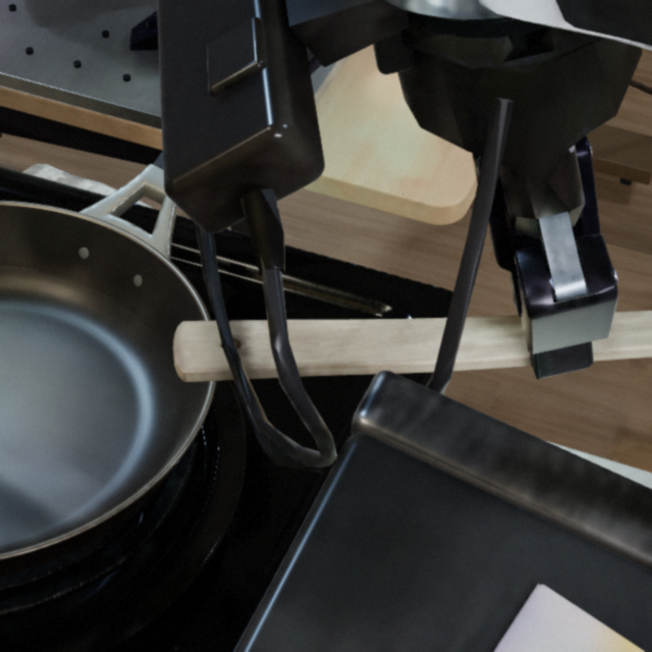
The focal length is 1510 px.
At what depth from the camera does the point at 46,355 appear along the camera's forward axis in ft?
2.26

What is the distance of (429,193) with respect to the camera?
3.312 feet

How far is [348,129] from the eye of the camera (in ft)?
3.46

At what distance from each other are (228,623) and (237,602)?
0.01 m

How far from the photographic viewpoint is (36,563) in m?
0.58

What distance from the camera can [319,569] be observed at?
1.131 ft

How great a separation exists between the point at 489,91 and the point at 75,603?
13.20 inches

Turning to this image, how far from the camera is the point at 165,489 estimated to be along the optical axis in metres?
0.64

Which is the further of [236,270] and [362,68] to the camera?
[362,68]

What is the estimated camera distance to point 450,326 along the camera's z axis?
15.47 inches

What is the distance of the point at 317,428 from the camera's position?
1.270 feet

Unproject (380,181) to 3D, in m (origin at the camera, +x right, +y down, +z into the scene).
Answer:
(0.037, -0.097, 1.017)

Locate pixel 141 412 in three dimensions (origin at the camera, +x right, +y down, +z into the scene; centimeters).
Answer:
(-8.1, 3.8, 66.3)

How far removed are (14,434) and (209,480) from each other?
8.6 cm

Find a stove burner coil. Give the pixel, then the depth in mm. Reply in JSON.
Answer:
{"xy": [163, 506], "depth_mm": 634}

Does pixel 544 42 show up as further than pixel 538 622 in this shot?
Yes

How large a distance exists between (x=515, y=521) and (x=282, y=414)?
34.0cm

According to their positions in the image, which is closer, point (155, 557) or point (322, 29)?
point (322, 29)
